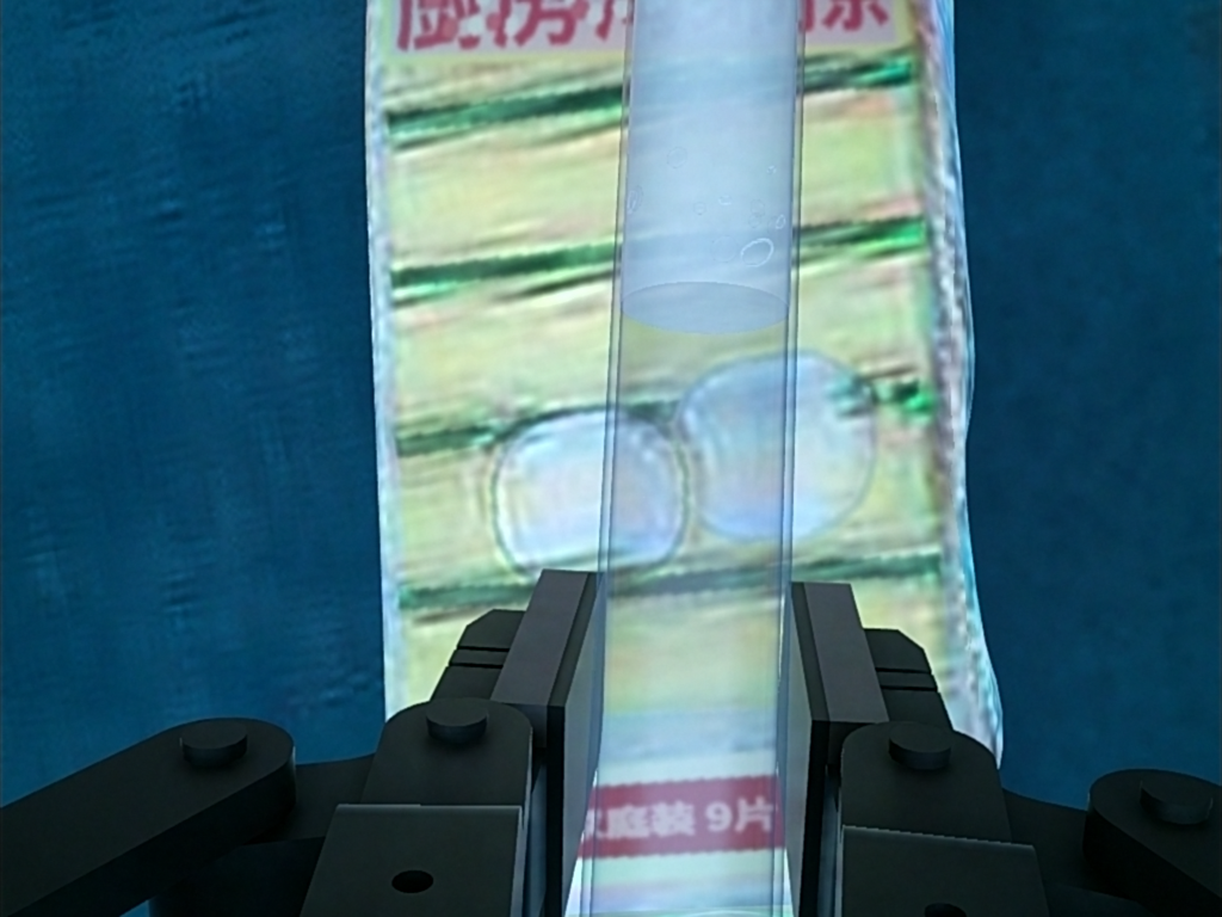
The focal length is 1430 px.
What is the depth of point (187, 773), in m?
0.108
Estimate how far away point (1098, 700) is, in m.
0.317
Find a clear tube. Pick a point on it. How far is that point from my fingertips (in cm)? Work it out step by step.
Where the fingertips would meet: pixel (690, 683), depth ≈ 15.3 cm
Clear tube: pixel (710, 497), depth ≈ 14.1 cm
Forward = object depth - fingertip depth = 14.1 - 15.3 = -1.2 cm
Right of the fingertips ≈ 0.1 cm
Down from the fingertips ≈ -2.0 cm
Distance = √(forward² + right² + down²) = √((-1.2)² + 0.1² + (-2.0)²) = 2.3 cm
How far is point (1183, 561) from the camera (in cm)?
31.6
